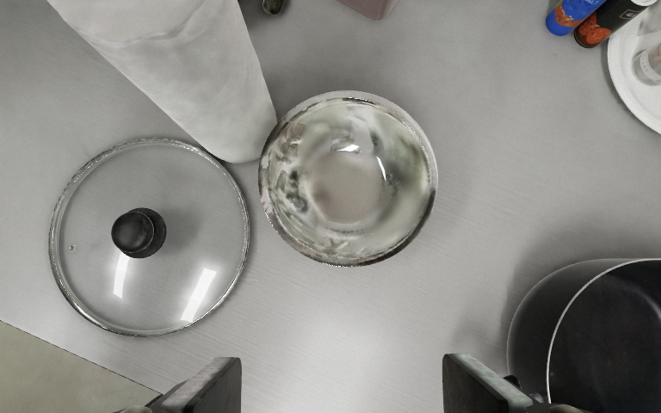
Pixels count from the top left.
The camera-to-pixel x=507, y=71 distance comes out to 50.5 cm.
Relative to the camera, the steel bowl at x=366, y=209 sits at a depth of 47.4 cm.
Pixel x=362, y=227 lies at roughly 46.6 cm from the camera.
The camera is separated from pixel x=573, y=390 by 44.9 cm.
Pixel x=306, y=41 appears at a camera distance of 50.4 cm.
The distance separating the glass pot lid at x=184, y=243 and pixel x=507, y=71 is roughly 48.2 cm.
